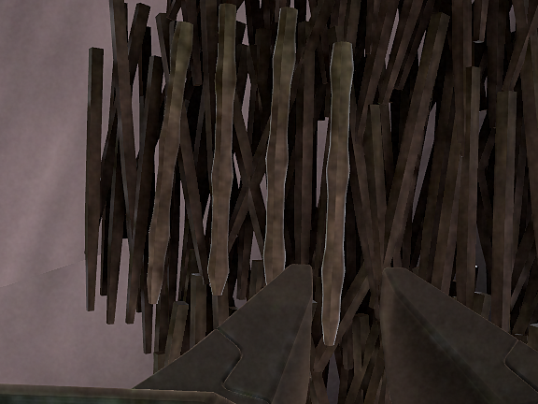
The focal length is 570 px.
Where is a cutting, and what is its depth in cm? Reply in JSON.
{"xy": [329, 270], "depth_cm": 15.9}
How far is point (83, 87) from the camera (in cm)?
22.0
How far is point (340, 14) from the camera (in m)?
0.163
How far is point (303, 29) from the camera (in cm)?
16.5
